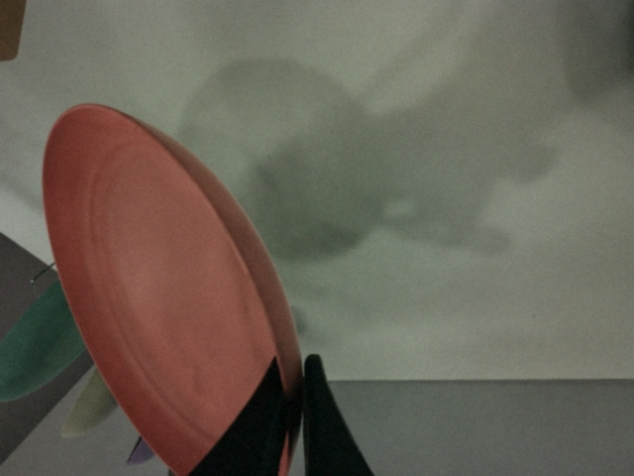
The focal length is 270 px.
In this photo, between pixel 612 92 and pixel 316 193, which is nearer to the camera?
pixel 612 92

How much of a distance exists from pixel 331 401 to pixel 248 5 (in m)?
0.216

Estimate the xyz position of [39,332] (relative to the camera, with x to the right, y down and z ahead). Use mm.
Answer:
(-249, 85, 238)

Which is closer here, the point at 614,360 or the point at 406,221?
the point at 406,221

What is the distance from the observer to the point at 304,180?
233 millimetres

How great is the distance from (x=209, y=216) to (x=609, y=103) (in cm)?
21.9

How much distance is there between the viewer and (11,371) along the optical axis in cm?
23.5

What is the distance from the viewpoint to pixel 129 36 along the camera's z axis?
0.198 meters

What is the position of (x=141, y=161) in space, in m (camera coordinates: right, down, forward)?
(-0.088, -0.038, 0.133)

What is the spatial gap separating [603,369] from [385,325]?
0.217 meters

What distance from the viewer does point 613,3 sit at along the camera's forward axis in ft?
0.405

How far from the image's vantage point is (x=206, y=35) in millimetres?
182

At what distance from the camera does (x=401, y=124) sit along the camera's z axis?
18.2 cm

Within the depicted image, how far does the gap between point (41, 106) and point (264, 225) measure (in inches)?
9.98

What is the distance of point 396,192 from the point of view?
21.5cm

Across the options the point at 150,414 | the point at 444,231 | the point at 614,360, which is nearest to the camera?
the point at 150,414

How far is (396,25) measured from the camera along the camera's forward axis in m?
0.150
